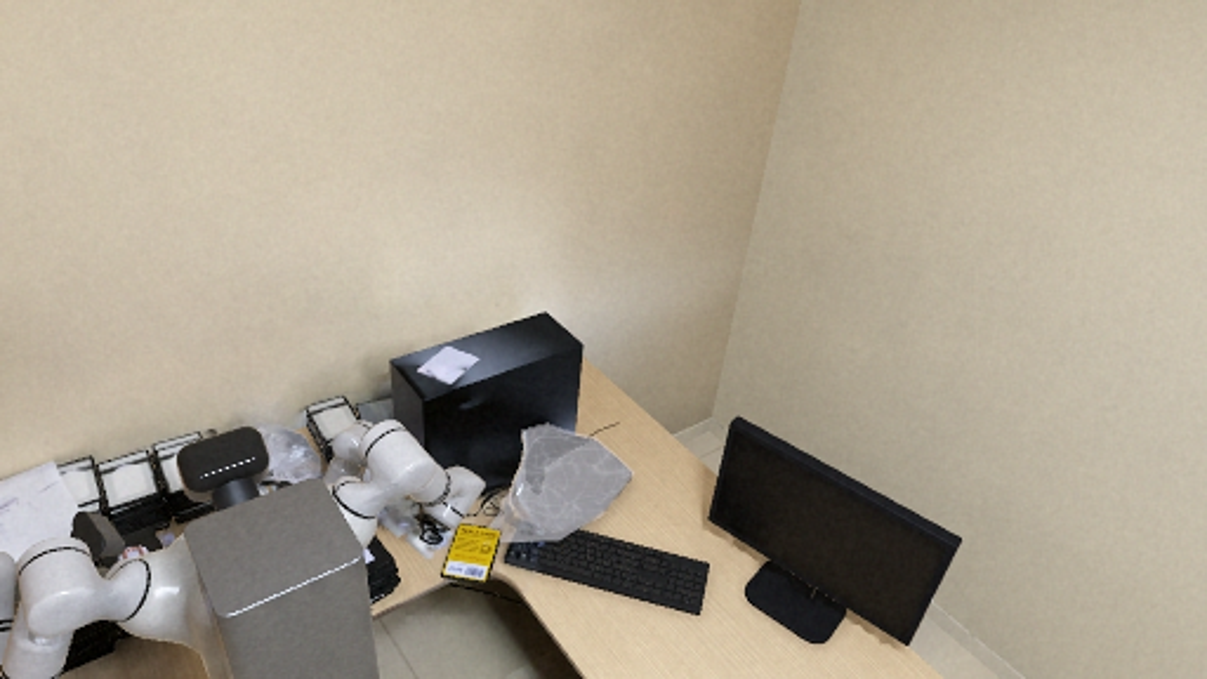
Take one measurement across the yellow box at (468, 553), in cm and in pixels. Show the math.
Physical size ≈ 10.4 cm
Opposite edges: (450, 547), (494, 562)
Size in the image = √((494 - 450)² + (562 - 547)²) = 46 px
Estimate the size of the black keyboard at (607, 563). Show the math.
Physical size ≈ 40.3 cm
Opposite edges: (524, 542), (704, 589)
Size in the image = √((704 - 524)² + (589 - 542)²) = 186 px
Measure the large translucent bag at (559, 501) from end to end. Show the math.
Physical size ≈ 25.9 cm
Opposite edges: (547, 539), (583, 434)
Size in the image = √((583 - 547)² + (539 - 434)²) = 111 px
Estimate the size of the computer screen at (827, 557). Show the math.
Physical size ≈ 47.0 cm
Opposite edges: (712, 495), (926, 612)
Size in the image = √((926 - 712)² + (612 - 495)²) = 244 px
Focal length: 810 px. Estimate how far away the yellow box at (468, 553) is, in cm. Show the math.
Distance from the camera = focal length × physical size / size in the image = 810 × 10.4 / 46 = 183.1 cm
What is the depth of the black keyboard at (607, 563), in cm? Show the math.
Distance from the camera = focal length × physical size / size in the image = 810 × 40.3 / 186 = 175.5 cm
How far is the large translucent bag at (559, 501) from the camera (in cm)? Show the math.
Distance from the camera = focal length × physical size / size in the image = 810 × 25.9 / 111 = 189.0 cm
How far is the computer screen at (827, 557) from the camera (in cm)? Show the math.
Distance from the camera = focal length × physical size / size in the image = 810 × 47.0 / 244 = 156.0 cm
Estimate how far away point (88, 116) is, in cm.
145.7
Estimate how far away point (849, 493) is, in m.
1.518
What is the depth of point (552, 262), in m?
2.332
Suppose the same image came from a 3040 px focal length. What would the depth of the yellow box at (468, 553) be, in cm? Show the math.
Distance from the camera = focal length × physical size / size in the image = 3040 × 10.4 / 46 = 687.3 cm
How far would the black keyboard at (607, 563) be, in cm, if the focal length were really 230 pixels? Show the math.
Distance from the camera = focal length × physical size / size in the image = 230 × 40.3 / 186 = 49.8 cm
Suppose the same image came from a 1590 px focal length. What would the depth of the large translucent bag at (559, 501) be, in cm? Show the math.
Distance from the camera = focal length × physical size / size in the image = 1590 × 25.9 / 111 = 371.0 cm
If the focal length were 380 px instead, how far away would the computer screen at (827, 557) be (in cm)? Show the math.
Distance from the camera = focal length × physical size / size in the image = 380 × 47.0 / 244 = 73.2 cm
